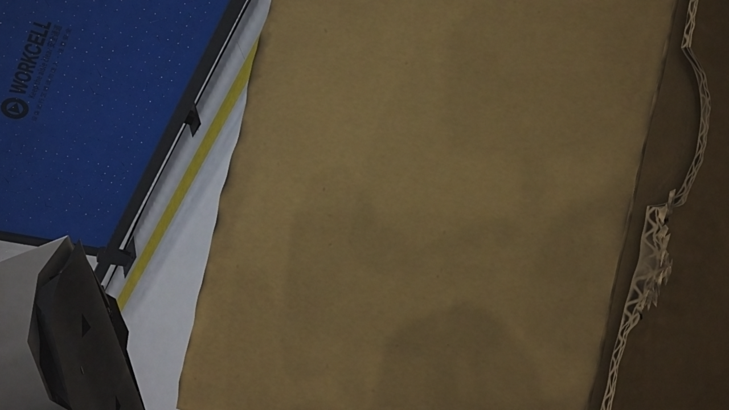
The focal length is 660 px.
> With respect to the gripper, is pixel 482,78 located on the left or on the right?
right
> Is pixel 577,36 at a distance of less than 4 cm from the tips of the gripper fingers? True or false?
False.
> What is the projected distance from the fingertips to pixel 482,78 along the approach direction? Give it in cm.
8.6
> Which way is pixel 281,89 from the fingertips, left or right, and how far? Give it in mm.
left by 44
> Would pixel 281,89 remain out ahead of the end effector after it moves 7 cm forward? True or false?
True.
